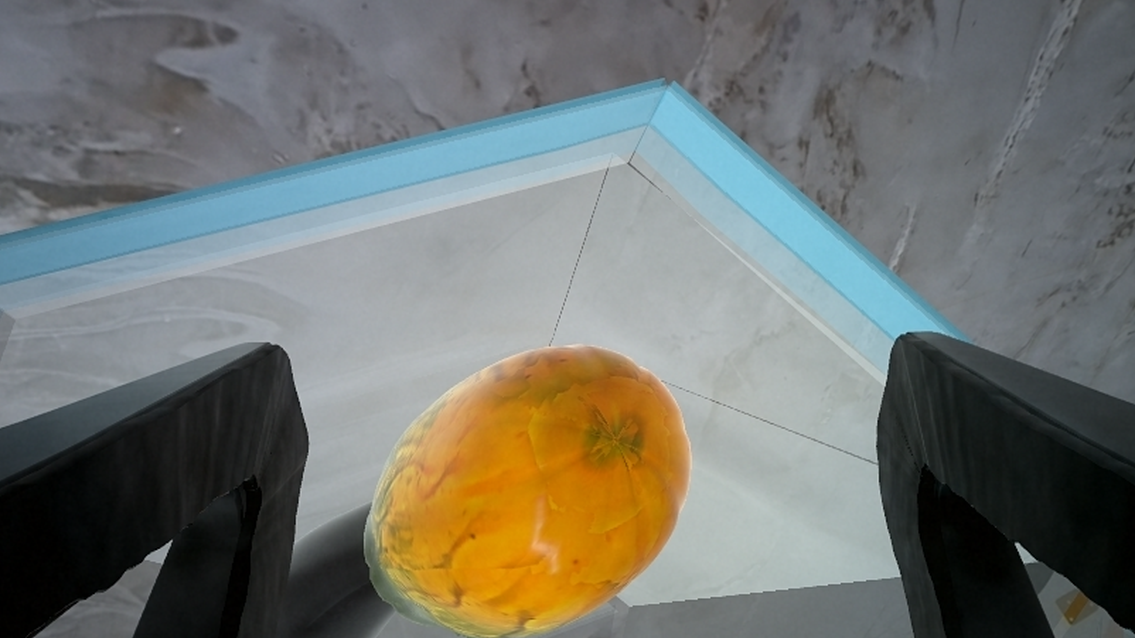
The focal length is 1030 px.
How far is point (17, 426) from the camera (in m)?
0.07
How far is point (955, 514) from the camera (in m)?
0.09
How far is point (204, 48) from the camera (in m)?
0.27
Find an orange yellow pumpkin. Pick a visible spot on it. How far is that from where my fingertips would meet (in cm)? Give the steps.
Where the fingertips would meet: at (596, 402), depth ≈ 9.9 cm
Orange yellow pumpkin: at (537, 504), depth ≈ 14.0 cm
Ahead = object depth - fingertip depth = 14.0 - 9.9 = 4.1 cm
Right of the fingertips ≈ -0.8 cm
Down from the fingertips ≈ 1.6 cm
Distance = √(ahead² + right² + down²) = √(4.1² + (-0.8)² + 1.6²) = 4.5 cm
